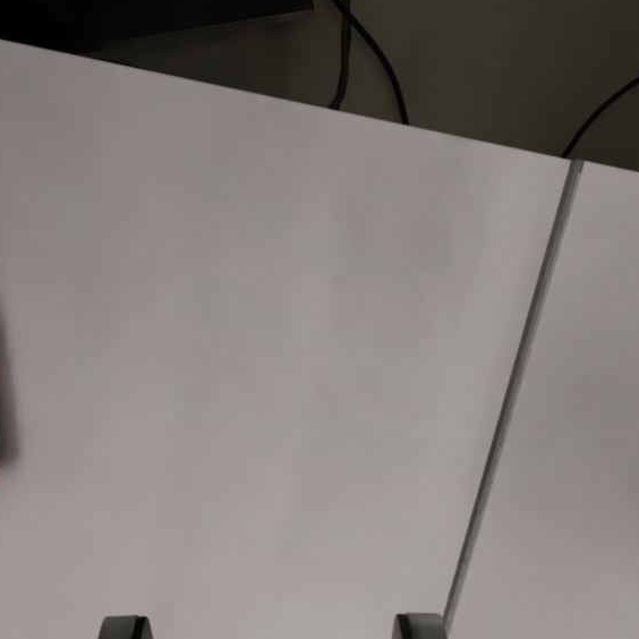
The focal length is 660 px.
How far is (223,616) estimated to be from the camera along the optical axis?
0.202 m

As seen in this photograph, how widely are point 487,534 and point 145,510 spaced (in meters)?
0.108

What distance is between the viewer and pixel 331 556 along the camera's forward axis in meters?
0.202

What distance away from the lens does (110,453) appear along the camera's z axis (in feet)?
0.644

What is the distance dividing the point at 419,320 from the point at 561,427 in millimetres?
55

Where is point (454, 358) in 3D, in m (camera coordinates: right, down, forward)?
(0.040, 0.013, 0.198)

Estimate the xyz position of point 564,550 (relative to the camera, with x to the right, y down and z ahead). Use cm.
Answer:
(7.8, 7.4, 20.4)

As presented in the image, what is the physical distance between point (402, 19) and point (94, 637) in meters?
0.869

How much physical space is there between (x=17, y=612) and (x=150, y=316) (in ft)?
0.353

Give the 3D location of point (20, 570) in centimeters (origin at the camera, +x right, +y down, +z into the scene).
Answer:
(-9.6, 8.1, 19.8)

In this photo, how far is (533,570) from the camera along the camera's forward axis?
0.671ft

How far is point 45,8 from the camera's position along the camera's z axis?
719 mm

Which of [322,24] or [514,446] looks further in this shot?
[322,24]

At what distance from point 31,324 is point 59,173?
0.043 m

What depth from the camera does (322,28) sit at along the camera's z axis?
0.905 metres

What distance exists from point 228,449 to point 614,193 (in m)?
0.133

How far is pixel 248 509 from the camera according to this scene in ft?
0.654

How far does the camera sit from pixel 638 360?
7.88 inches

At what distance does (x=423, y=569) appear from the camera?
8.00 inches
